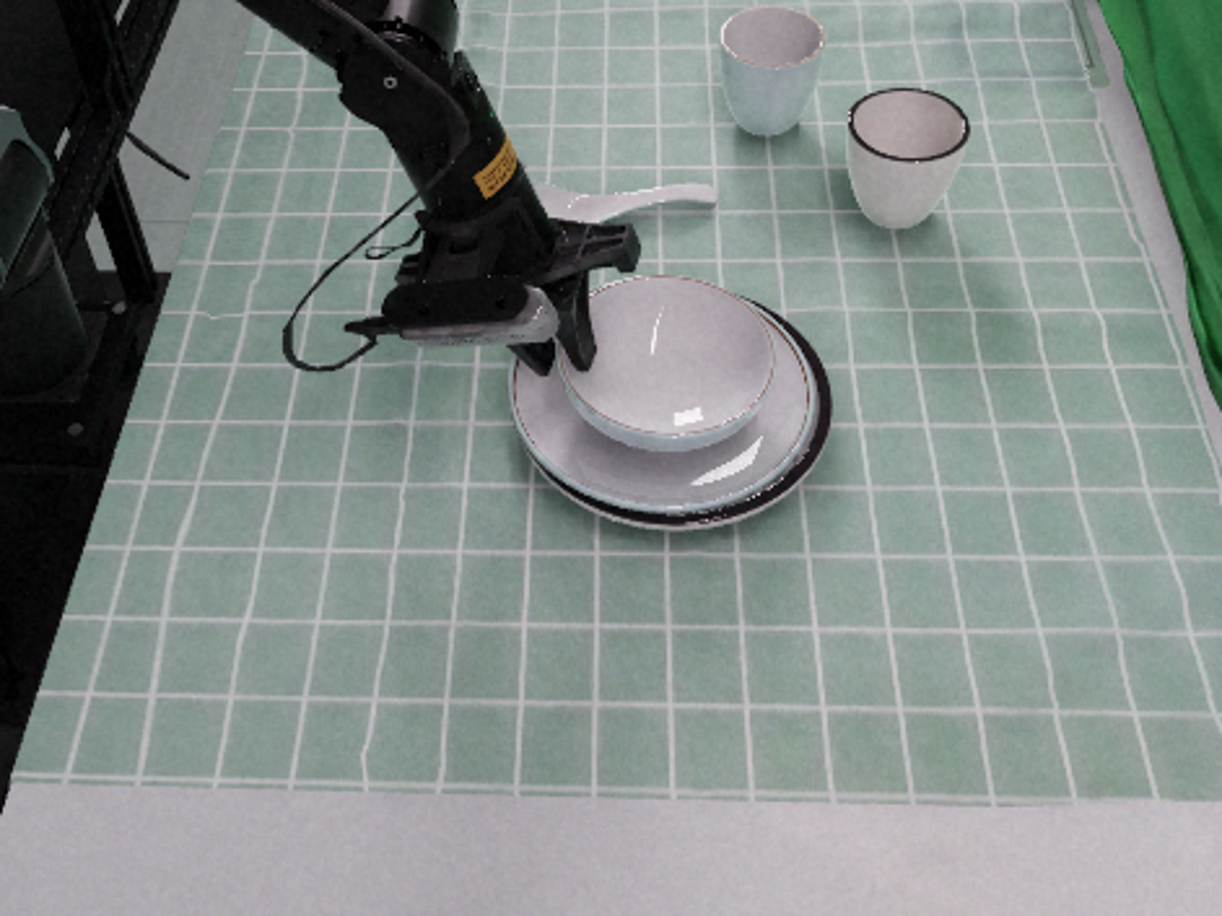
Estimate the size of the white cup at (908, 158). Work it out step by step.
True size ≈ 9.1 cm
Edges: (908, 88), (908, 227)
Size in the image = 227 - 88 = 139 px
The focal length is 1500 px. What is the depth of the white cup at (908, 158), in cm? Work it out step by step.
Depth = focal length × true size / size in the image = 1500 × 9.1 / 139 = 98.2 cm
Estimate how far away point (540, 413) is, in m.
0.88
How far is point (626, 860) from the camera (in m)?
0.72
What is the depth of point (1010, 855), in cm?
71.0
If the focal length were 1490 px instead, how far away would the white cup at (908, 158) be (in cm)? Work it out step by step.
Depth = focal length × true size / size in the image = 1490 × 9.1 / 139 = 97.5 cm
